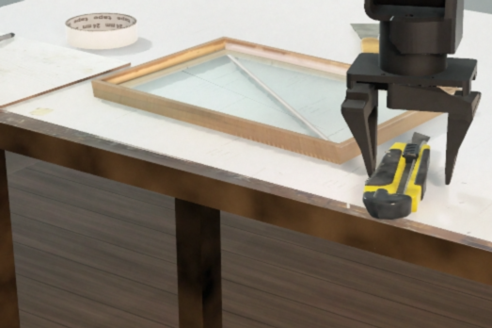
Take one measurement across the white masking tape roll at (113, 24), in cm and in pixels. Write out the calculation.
Actual size ≈ 8.3 cm
Opposite edges: (65, 30), (137, 30)
Size in pixels = 137 - 65 = 72 px
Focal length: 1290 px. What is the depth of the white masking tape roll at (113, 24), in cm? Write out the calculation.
Depth = focal length · actual size / size in pixels = 1290 · 8.3 / 72 = 148.7 cm
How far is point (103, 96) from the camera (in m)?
1.33
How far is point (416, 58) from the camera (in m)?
1.05
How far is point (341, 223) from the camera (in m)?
1.07
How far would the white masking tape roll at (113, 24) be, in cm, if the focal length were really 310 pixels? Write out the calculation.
Depth = focal length · actual size / size in pixels = 310 · 8.3 / 72 = 35.7 cm
